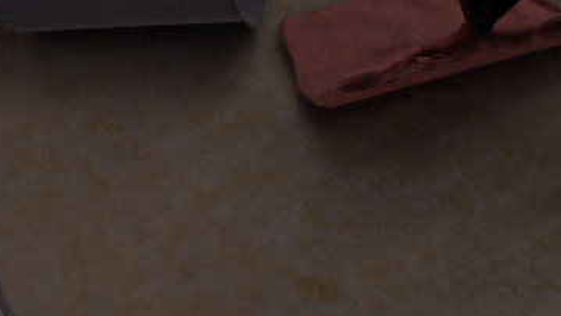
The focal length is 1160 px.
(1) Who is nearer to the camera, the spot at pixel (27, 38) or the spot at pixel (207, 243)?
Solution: the spot at pixel (207, 243)
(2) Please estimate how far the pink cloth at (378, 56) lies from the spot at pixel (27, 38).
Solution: 425 mm
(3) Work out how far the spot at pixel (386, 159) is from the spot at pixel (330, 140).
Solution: 65 mm
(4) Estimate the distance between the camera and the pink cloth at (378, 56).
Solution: 1230 mm
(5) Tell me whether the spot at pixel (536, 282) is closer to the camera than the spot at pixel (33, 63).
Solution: yes
